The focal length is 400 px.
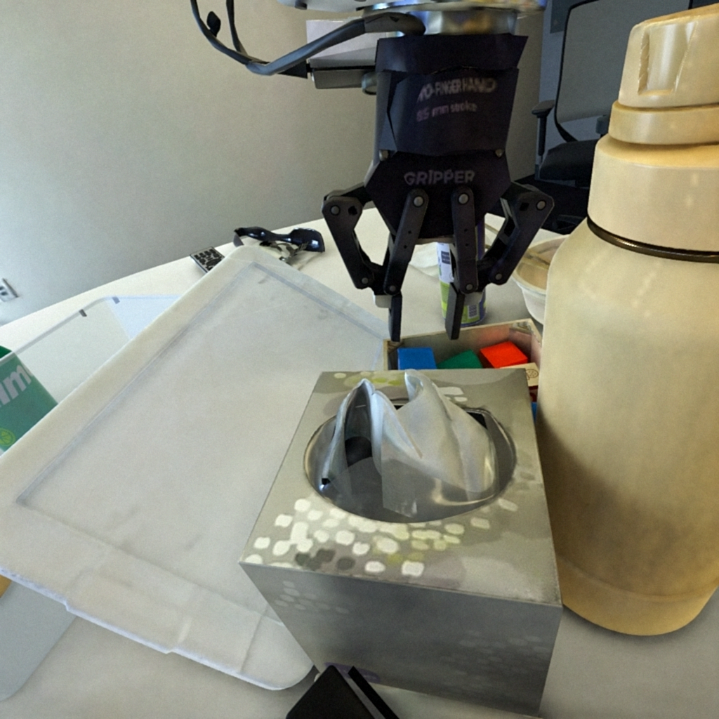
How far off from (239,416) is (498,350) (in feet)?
0.731

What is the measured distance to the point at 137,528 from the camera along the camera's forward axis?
0.752 ft

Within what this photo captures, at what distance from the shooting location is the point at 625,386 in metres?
0.127

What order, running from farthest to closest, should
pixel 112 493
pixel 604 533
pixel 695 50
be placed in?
pixel 112 493, pixel 604 533, pixel 695 50

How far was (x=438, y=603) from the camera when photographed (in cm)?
13.3

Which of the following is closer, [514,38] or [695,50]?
[695,50]

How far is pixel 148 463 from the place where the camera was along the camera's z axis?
0.253m

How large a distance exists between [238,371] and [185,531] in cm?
12.7

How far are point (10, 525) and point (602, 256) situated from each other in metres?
0.286

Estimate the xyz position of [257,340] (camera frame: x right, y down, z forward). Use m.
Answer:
(-0.091, -0.017, 0.357)

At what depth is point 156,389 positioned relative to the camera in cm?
28.7

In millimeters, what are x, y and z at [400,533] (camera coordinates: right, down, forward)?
(15, 62, 145)

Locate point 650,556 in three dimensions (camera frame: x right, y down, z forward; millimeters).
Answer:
(120, 81, 166)

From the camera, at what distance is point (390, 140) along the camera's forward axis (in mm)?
209

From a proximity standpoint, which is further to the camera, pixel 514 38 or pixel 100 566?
pixel 100 566

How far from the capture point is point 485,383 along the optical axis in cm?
19.7

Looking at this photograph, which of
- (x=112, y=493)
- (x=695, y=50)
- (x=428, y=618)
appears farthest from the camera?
(x=112, y=493)

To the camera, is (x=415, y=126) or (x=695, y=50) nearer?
(x=695, y=50)

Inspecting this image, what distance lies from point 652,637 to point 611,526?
0.331ft

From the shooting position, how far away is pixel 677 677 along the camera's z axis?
0.645 ft

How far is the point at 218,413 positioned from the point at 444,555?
8.24 inches

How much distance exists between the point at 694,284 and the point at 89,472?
0.291 m

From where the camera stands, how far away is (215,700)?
0.742 ft
